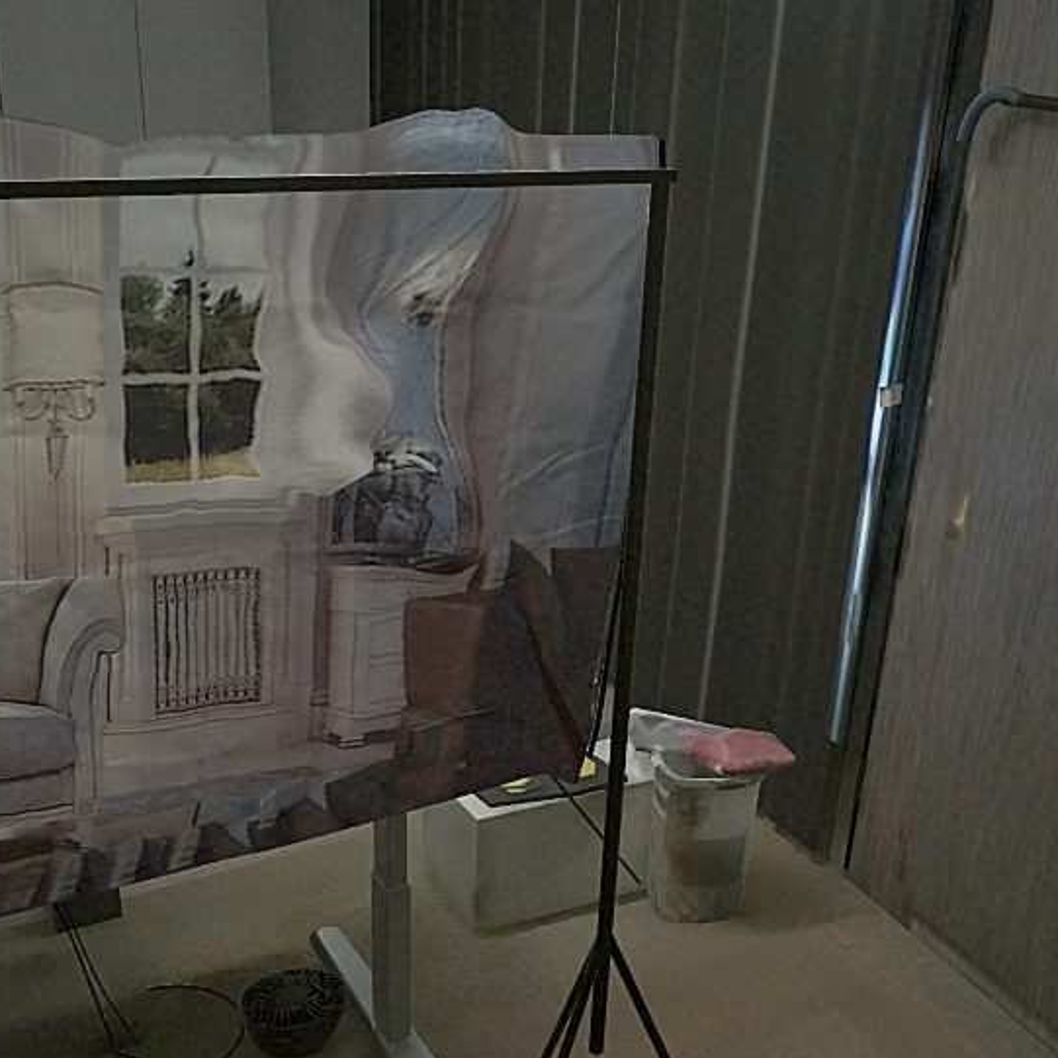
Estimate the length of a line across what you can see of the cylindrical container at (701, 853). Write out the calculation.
Real size ≈ 45.0 cm
Opposite edges: (677, 923), (714, 725)
Size in pixels = sqrt((714 - 677)^2 + (923 - 725)^2) = 201 px
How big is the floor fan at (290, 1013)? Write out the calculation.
Real size ≈ 19.8 cm
Opposite edges: (240, 1021), (345, 1006)
Size in pixels = sqrt((345 - 240)^2 + (1021 - 1006)^2) = 106 px
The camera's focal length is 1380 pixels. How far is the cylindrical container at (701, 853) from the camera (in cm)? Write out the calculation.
Depth = focal length * real size / size in pixels = 1380 * 45.0 / 201 = 309.0 cm
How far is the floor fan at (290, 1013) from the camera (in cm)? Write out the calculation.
Depth = focal length * real size / size in pixels = 1380 * 19.8 / 106 = 257.8 cm
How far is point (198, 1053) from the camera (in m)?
2.646
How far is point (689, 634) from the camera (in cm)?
363.9
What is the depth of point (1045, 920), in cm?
272.8
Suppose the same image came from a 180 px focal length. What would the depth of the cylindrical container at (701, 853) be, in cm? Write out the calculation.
Depth = focal length * real size / size in pixels = 180 * 45.0 / 201 = 40.3 cm
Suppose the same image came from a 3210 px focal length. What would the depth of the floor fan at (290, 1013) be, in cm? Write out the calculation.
Depth = focal length * real size / size in pixels = 3210 * 19.8 / 106 = 599.6 cm
